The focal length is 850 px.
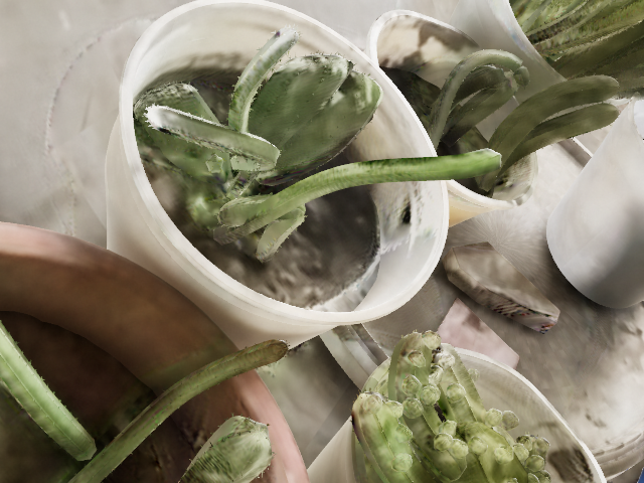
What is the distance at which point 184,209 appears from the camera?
0.311 meters

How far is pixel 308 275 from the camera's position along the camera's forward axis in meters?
0.328

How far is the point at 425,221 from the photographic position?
1.101 feet

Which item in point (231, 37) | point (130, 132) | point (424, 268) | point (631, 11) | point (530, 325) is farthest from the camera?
point (530, 325)

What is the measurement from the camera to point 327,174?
27.4 centimetres

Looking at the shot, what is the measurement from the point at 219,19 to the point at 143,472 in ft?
0.552

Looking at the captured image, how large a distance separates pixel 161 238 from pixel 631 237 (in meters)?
0.281

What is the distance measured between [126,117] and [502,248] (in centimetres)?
28.0

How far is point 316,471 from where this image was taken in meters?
0.338

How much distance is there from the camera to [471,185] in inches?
16.52

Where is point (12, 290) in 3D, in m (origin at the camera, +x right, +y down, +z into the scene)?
(-0.097, 0.015, 0.268)

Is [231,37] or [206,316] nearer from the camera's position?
[206,316]

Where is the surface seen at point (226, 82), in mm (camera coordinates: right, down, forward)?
(-40, -67, 360)

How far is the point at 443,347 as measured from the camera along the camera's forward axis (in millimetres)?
318

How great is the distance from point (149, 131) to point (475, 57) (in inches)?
6.60

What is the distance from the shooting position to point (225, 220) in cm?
29.2

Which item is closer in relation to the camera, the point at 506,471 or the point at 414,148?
the point at 506,471
